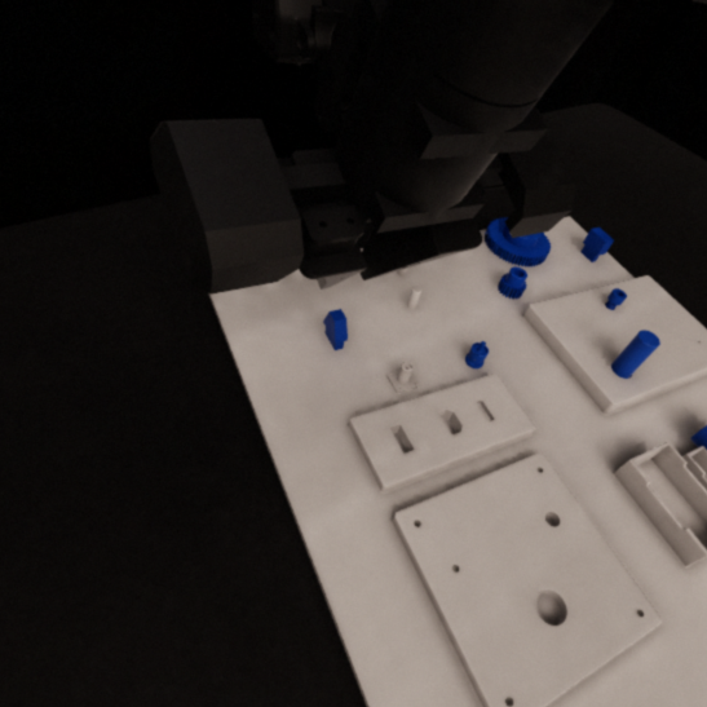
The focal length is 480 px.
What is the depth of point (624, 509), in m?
0.308
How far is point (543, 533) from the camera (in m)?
0.278
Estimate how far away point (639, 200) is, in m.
0.592
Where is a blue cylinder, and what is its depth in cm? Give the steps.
Position in the image: (635, 352)
Edges: (616, 374), (653, 333)
Apparent size = √((653 - 616)² + (374 - 333)²) = 55 px
True size ≈ 3.9 cm
Depth = focal length × true size / apparent size = 480 × 3.9 / 55 = 34.0 cm
